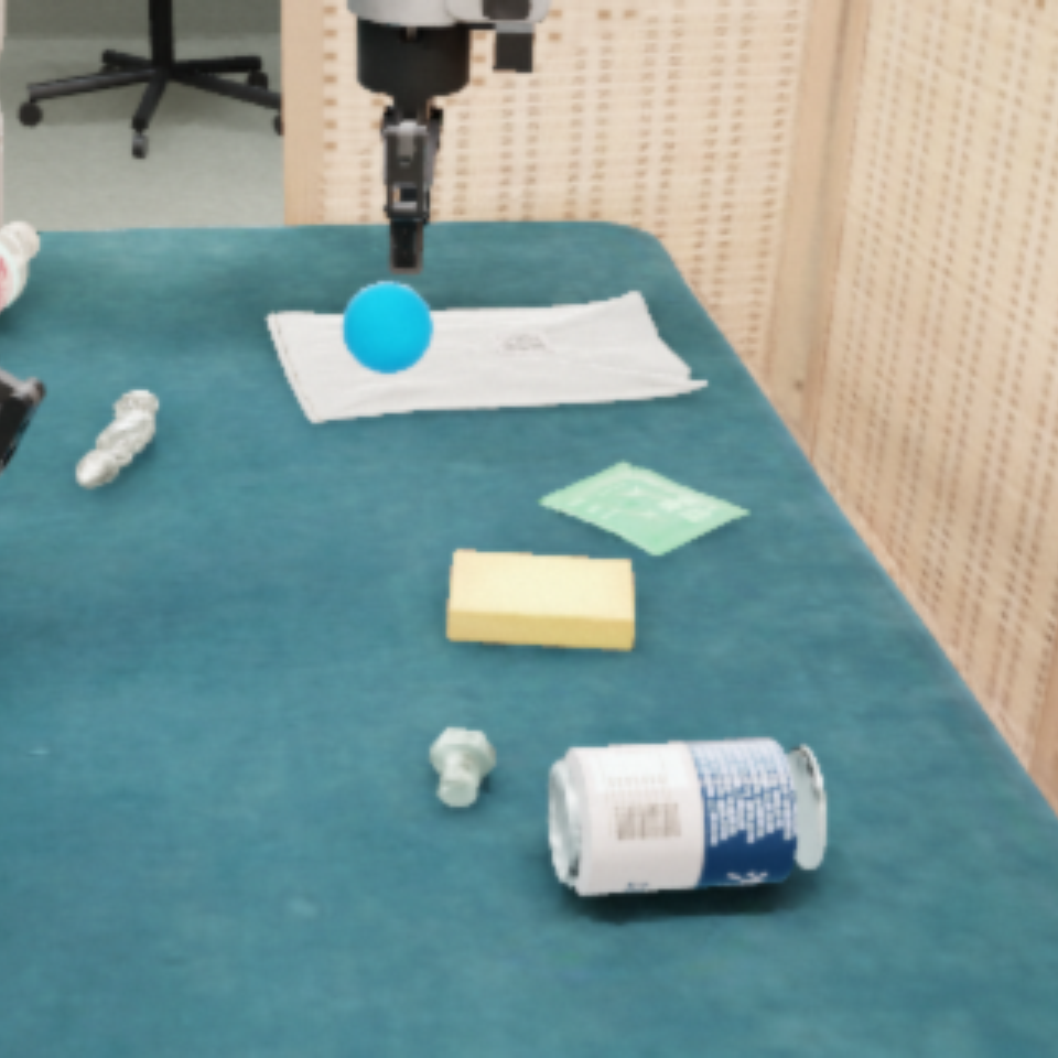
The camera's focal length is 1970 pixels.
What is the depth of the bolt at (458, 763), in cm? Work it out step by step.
True size: about 3.6 cm
Endpoints: (440, 795), (478, 731)
Size in the image = sqrt((478 - 440)^2 + (795 - 731)^2) = 74 px
Depth = focal length * true size / size in the image = 1970 * 3.6 / 74 = 95.8 cm
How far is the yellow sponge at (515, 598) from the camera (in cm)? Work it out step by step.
True size: about 9.9 cm
Endpoints: (450, 595), (634, 605)
Size in the image = sqrt((634 - 450)^2 + (605 - 595)^2) = 184 px
Depth = focal length * true size / size in the image = 1970 * 9.9 / 184 = 106.0 cm
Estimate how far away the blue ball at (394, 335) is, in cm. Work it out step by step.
True size: about 6.3 cm
Endpoints: (354, 294), (419, 360)
Size in the image = sqrt((419 - 354)^2 + (360 - 294)^2) = 93 px
Depth = focal length * true size / size in the image = 1970 * 6.3 / 93 = 133.5 cm
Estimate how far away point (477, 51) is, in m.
1.635
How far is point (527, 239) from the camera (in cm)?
164.1
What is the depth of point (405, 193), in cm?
136.9
